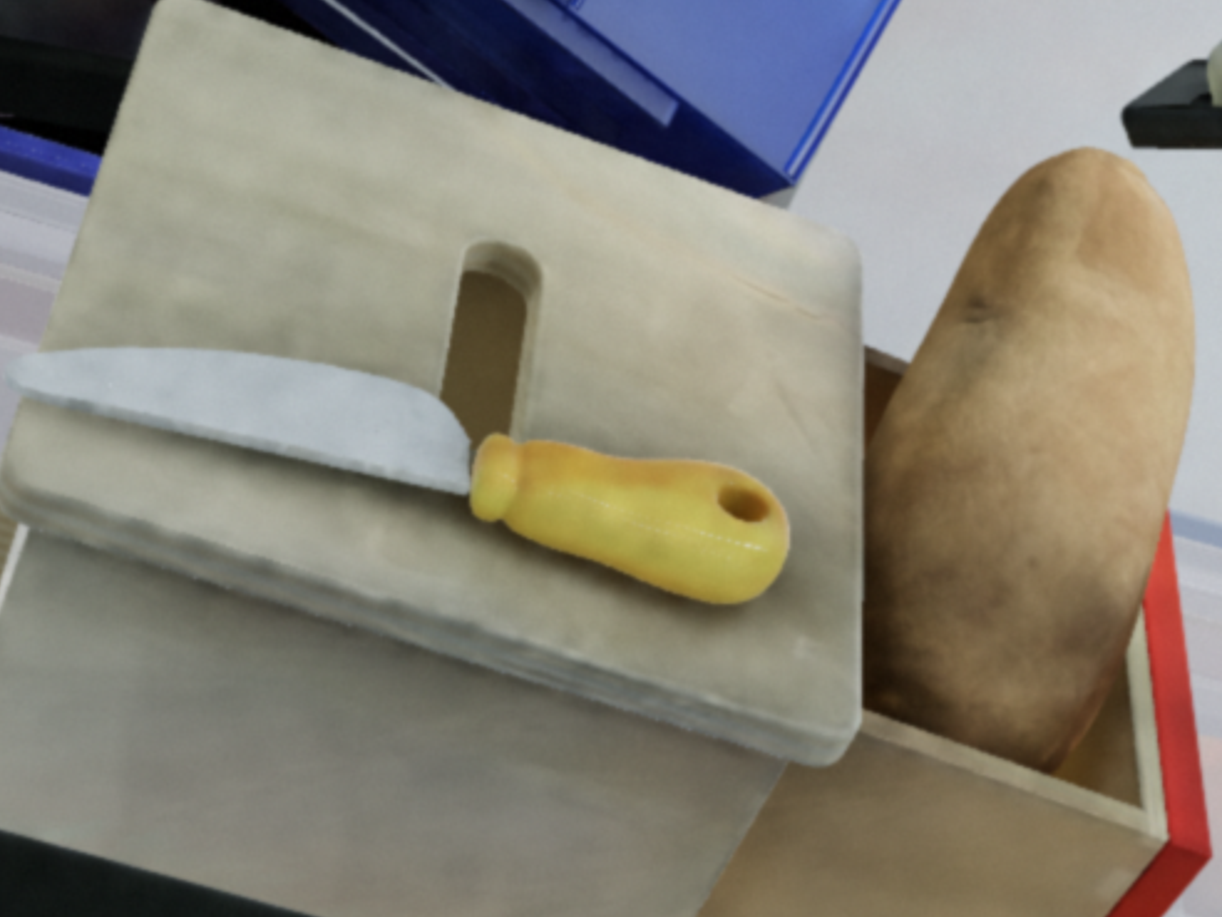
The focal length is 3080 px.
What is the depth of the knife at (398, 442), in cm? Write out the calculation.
Physical size ≈ 12.2 cm
Edge pixels: (74, 350), (787, 554)
Size in pixels = √((787 - 74)² + (554 - 350)²) = 742 px
Distance from the camera = focal length × physical size / size in pixels = 3080 × 12.2 / 742 = 50.6 cm
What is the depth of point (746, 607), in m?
0.534
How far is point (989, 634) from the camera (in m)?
0.559
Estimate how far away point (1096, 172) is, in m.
0.610
